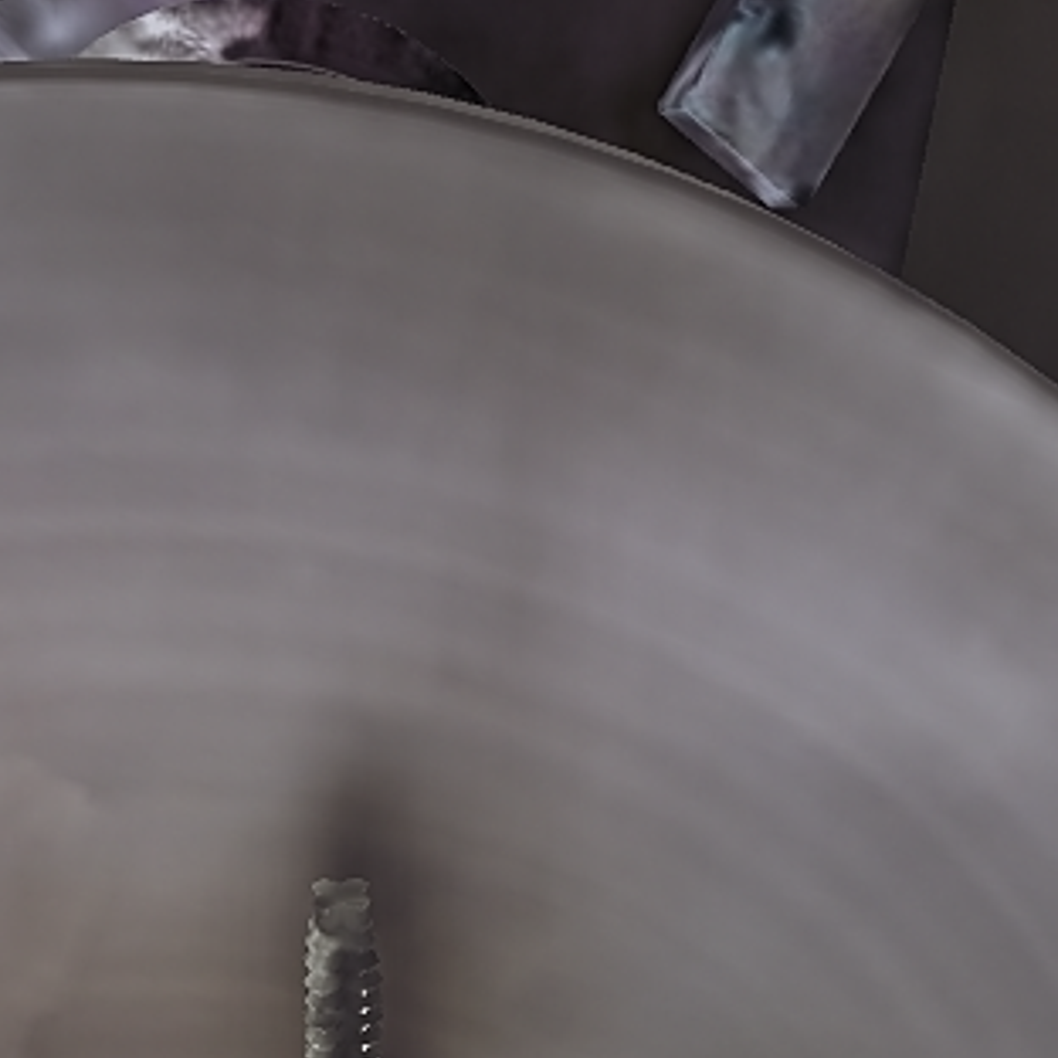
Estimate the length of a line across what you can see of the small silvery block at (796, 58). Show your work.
Actual size ≈ 7.7 cm
Opposite edges: (712, 9), (867, 99)
Apparent size = √((867 - 712)² + (99 - 9)²) = 179 px
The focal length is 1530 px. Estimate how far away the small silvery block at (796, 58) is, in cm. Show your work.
Depth = focal length · actual size / apparent size = 1530 · 7.7 / 179 = 65.8 cm
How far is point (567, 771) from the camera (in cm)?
11.1
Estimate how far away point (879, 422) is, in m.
0.101
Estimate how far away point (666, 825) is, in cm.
11.3
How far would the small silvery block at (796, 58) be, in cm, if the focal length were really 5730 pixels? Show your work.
Depth = focal length · actual size / apparent size = 5730 · 7.7 / 179 = 246.5 cm
